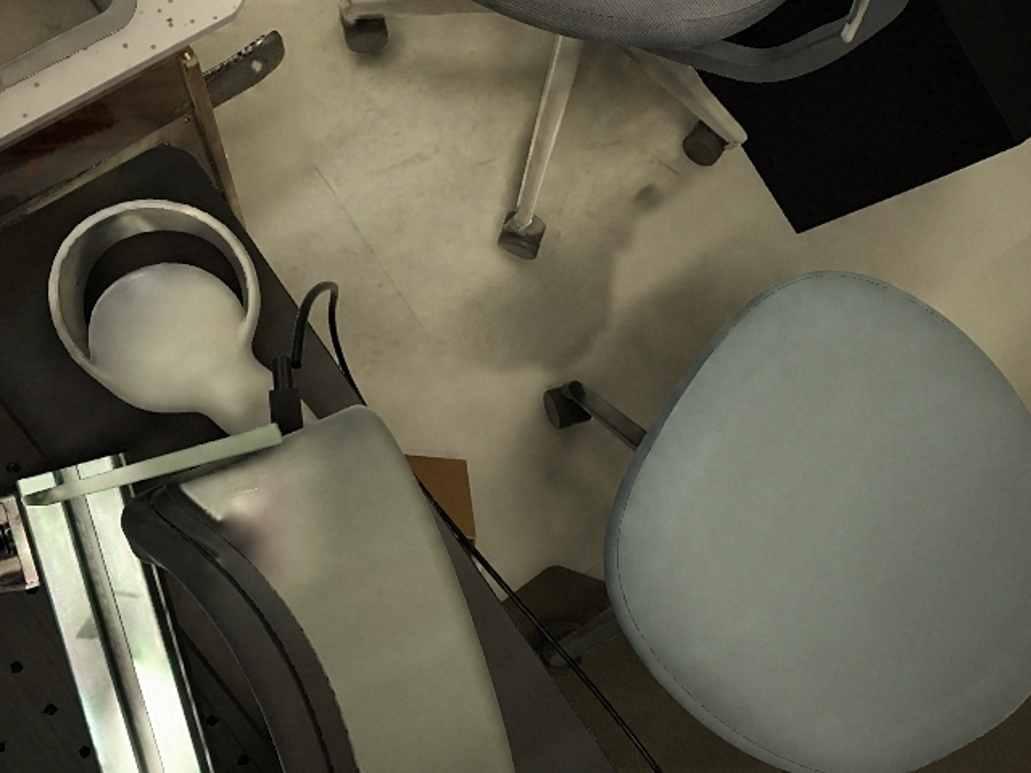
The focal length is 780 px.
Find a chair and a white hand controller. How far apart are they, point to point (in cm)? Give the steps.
Chair: pixel (677, 39), depth ≈ 73.5 cm
White hand controller: pixel (158, 345), depth ≈ 35.0 cm
Offset in the image plane ≈ 44.6 cm
Depth offset = 73.5 - 35.0 = 38.5 cm
Straight-line distance = √(offset in the image plane² + depth offset²) = √(44.6² + 38.5²) = 58.9 cm
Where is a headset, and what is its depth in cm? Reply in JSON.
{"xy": [314, 624], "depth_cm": 24.7}
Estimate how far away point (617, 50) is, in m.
1.224
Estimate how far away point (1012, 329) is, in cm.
136.8
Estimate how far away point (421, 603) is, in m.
0.255
